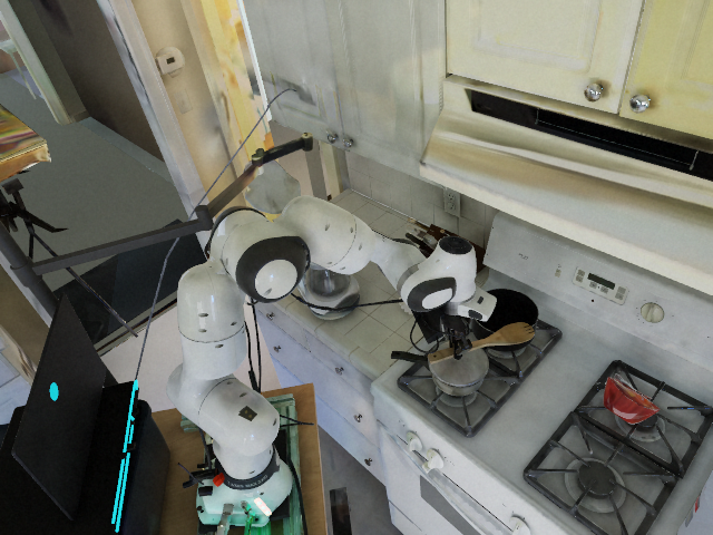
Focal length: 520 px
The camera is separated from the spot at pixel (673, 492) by 3.8 ft.
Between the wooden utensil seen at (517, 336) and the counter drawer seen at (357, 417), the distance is 2.3 ft.
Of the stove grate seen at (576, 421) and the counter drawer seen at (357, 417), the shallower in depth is the stove grate.
